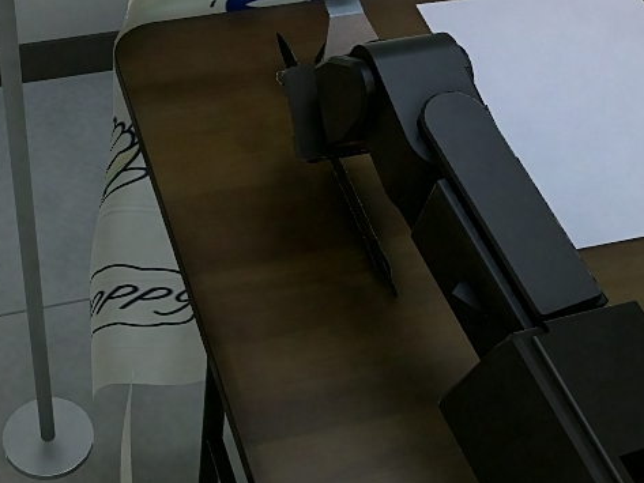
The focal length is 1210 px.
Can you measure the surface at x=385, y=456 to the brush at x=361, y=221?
0.190 m
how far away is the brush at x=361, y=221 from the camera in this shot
0.899 m
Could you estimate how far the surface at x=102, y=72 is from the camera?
2.080 m
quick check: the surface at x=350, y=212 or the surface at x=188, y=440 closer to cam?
The surface at x=350, y=212
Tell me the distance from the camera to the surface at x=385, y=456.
0.785 m
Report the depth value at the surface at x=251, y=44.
1.036 m
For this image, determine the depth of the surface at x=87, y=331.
1.720 m
